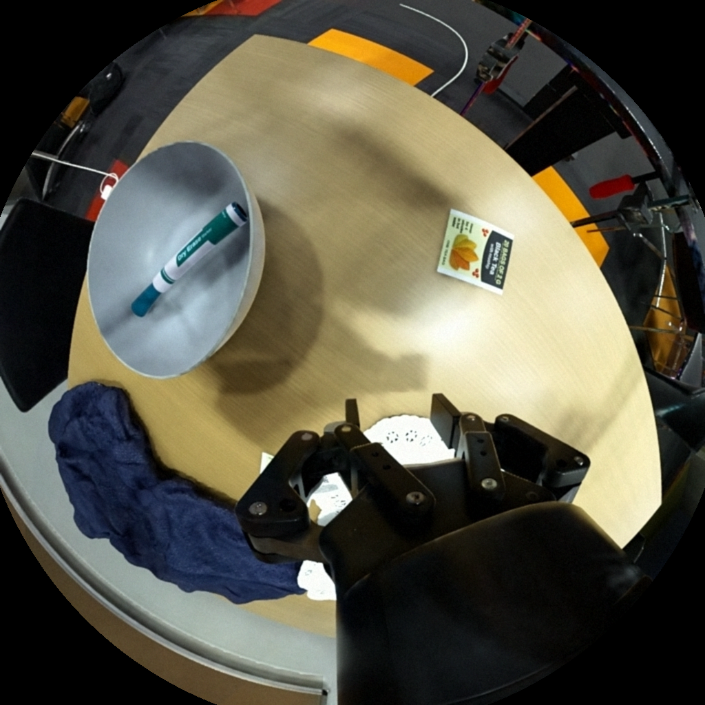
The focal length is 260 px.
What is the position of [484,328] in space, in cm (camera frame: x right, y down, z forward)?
(11.1, -2.0, 20.0)

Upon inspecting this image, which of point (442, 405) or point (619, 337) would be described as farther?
point (619, 337)

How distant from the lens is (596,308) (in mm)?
188

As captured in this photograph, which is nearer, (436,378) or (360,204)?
(360,204)

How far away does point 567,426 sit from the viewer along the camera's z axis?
0.222m

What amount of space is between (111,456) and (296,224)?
14.48 inches

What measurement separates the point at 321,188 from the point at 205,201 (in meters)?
0.102

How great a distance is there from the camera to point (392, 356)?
20.8 cm

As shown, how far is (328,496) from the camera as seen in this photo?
9.73 inches

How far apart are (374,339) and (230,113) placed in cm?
26.4

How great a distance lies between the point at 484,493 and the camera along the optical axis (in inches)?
2.55

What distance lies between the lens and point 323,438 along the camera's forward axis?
12.0 cm

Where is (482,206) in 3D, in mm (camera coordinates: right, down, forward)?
(109, -122, 175)

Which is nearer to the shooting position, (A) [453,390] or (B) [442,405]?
(B) [442,405]

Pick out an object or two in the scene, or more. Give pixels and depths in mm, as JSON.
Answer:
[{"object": "navy blue cloth", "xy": [218, 561], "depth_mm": 225}, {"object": "tea packet", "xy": [465, 247], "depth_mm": 182}, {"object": "marker", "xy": [177, 267], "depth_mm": 162}]

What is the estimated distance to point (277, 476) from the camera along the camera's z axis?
8.4 centimetres

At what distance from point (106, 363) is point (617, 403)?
0.666 metres

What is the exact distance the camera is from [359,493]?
0.081 metres
